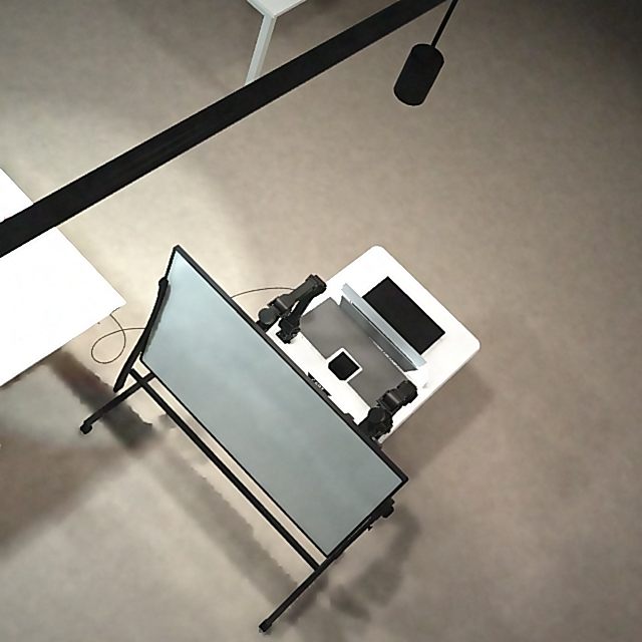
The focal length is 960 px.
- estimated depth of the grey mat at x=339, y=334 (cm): 426
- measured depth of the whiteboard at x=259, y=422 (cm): 382
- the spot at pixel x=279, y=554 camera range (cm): 447
